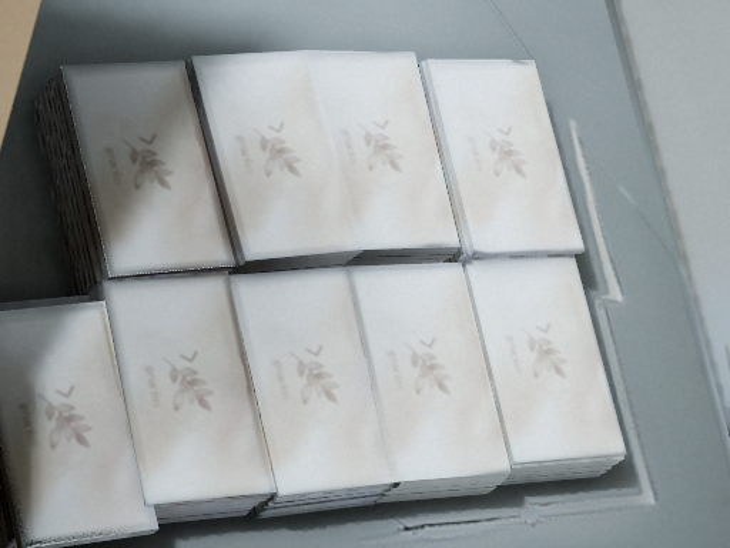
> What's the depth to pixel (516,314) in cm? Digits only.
89.7
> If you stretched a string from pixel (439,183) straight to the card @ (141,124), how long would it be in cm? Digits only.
12.6
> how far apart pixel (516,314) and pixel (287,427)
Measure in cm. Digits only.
11.7
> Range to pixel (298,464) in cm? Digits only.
83.2
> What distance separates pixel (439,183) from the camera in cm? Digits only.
90.6
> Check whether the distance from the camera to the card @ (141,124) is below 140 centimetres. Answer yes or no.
Yes.
